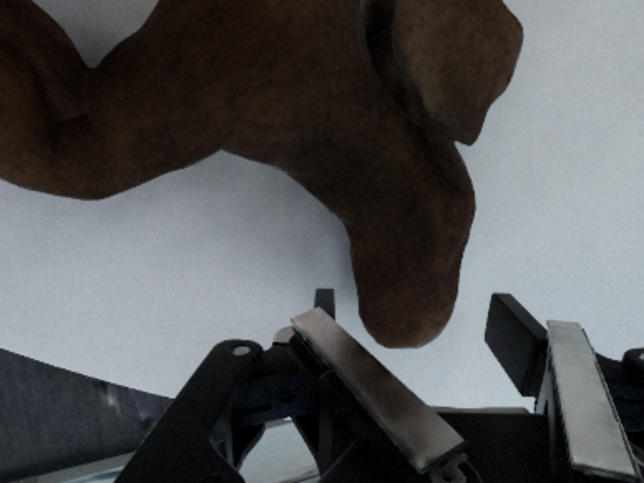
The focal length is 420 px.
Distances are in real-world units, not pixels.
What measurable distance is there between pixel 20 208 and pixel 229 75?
3.34 inches

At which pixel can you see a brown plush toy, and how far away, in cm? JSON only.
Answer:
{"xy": [344, 136], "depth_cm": 11.2}

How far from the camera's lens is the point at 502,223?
203 millimetres

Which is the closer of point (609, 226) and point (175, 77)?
point (175, 77)

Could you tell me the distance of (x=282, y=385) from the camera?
0.112 m

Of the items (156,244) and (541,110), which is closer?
(156,244)

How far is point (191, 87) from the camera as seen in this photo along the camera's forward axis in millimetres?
98

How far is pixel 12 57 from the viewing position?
9.2 cm

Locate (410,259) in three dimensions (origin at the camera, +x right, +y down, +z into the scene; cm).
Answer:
(3.0, 0.6, 13.8)

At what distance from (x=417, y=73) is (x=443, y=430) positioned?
89 millimetres

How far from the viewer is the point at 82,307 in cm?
14.5

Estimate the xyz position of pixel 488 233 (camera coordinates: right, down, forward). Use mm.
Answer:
(82, -4, 202)

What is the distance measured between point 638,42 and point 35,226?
27.6 cm

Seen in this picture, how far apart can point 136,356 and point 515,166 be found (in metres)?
0.184

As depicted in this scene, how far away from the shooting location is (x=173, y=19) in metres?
0.097

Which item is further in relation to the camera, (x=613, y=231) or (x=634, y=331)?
(x=634, y=331)

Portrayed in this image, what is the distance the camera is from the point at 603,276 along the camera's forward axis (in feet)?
0.790

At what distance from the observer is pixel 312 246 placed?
6.70 inches
